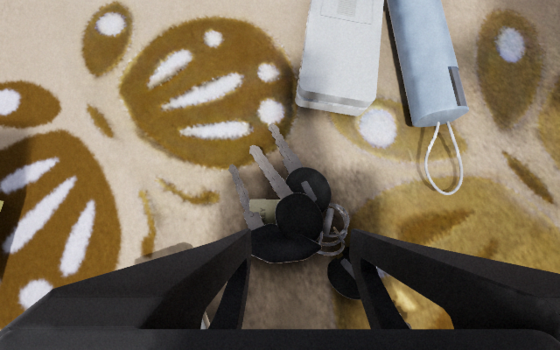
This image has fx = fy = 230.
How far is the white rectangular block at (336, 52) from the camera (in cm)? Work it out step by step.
True size ~ 4.9 cm
Endpoints: (302, 48), (378, 59)
Size in the image = sqrt((378 - 302)**2 + (59 - 48)**2) = 77 px
Distance = focal length * true size / size in the image = 230 * 4.9 / 77 = 14.6 cm
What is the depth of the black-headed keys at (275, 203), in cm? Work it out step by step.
True size ~ 2.5 cm
Endpoints: (261, 219), (290, 189)
Size in the image = sqrt((290 - 261)**2 + (219 - 189)**2) = 42 px
Distance = focal length * true size / size in the image = 230 * 2.5 / 42 = 13.7 cm
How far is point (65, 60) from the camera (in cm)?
16.0
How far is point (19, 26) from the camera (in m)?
0.171
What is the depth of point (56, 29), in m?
0.168
